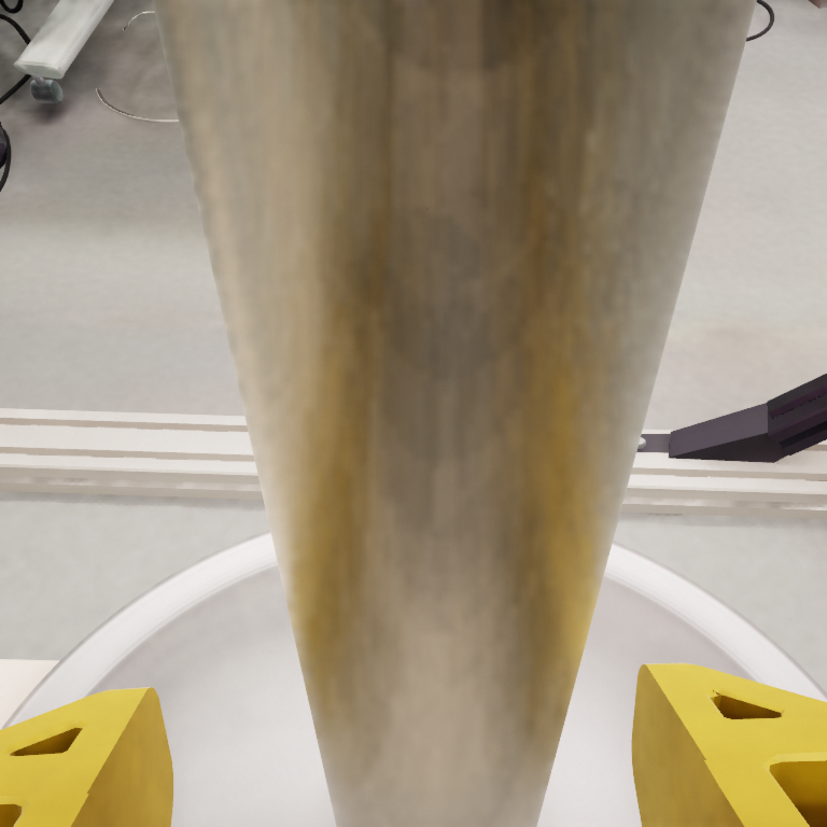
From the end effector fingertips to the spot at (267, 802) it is 2in.
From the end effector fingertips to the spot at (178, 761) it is 2in.
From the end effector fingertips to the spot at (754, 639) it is 4in.
